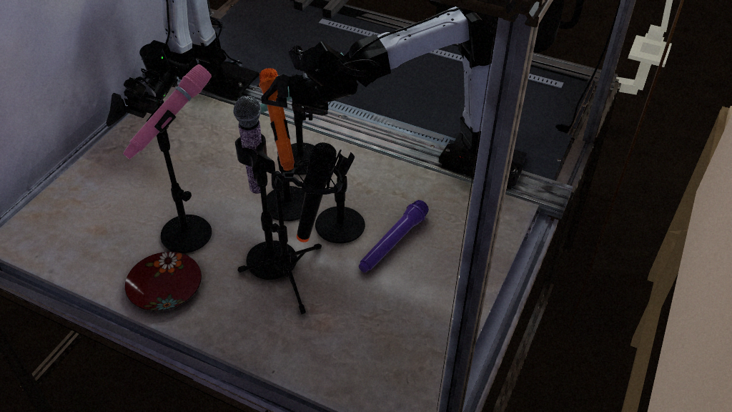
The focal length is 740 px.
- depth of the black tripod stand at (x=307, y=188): 140cm
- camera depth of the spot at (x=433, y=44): 152cm
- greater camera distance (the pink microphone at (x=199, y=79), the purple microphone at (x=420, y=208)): the purple microphone
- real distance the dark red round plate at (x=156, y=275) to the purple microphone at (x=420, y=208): 61cm
